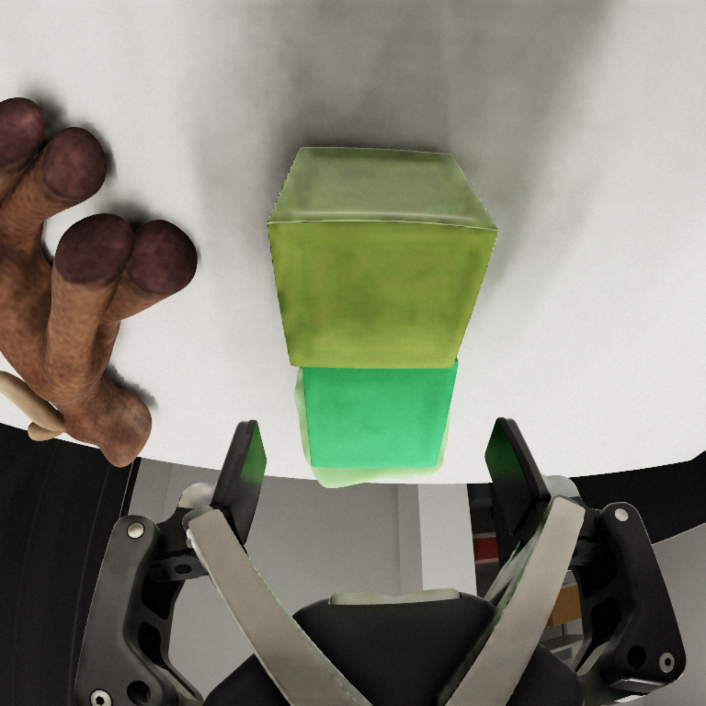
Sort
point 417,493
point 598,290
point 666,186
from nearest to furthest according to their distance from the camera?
1. point 666,186
2. point 598,290
3. point 417,493

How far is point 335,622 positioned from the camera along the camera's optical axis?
2.54 inches

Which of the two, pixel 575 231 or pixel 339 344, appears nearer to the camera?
pixel 339 344

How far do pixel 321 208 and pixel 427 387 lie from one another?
0.073 m

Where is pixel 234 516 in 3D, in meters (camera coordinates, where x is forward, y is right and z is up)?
(0.095, -0.034, -0.047)

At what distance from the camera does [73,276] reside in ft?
0.334

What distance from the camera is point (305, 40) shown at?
3.23 inches

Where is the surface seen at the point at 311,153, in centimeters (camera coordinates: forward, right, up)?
(10.8, -1.4, 6.6)

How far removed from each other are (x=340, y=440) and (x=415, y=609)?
0.080m

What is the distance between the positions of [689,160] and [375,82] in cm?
13.8

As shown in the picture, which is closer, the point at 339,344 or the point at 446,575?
the point at 339,344

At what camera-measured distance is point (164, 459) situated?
1.144 ft

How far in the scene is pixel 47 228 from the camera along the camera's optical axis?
0.418 ft

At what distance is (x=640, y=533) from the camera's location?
0.072 m

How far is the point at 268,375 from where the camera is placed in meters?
0.219

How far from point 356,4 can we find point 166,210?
0.105m

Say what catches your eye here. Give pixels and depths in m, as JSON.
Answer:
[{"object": "yellow green cube", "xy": [414, 219], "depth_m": 0.078}, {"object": "brown toy", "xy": [99, 249], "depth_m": 0.105}]

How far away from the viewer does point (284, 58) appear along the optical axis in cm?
8.6
